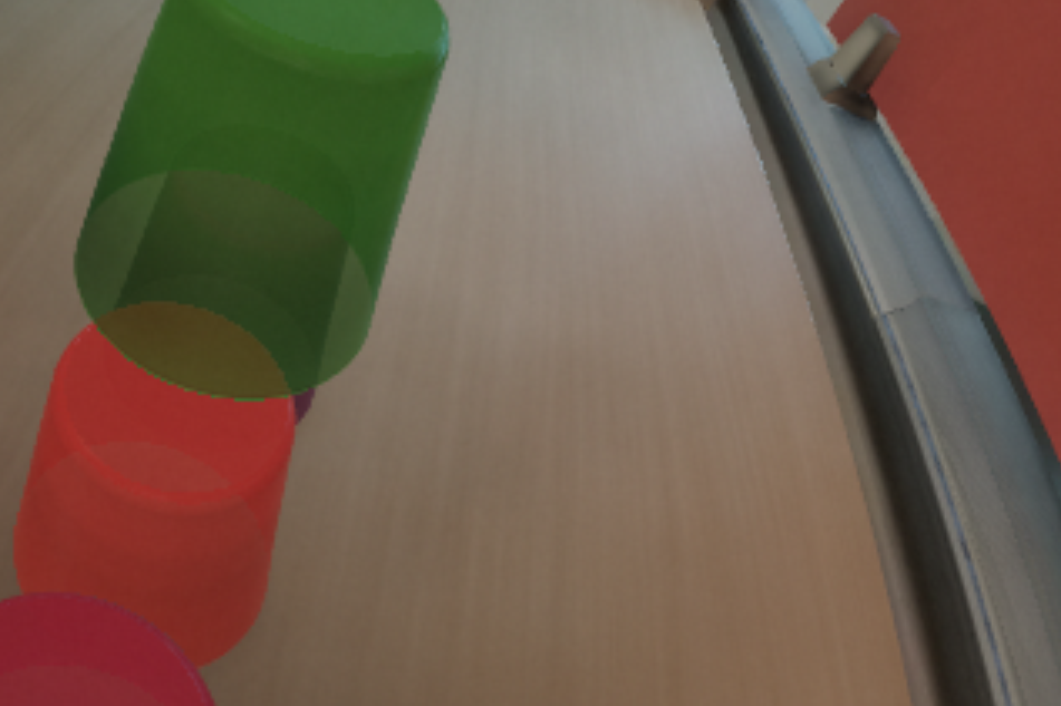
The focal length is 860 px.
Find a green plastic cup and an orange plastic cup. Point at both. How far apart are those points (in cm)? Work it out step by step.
Green plastic cup: at (272, 235), depth ≈ 15.7 cm
Orange plastic cup: at (172, 490), depth ≈ 15.9 cm
Difference in the image plane ≈ 5.6 cm
Depth difference = 15.9 − 15.7 = 0.2 cm
Straight-line distance = √(difference in the image plane² + depth difference²) = √(5.6² + 0.2²) = 5.6 cm
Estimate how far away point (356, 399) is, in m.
0.302
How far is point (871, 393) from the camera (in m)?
0.455
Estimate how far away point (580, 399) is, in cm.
35.3
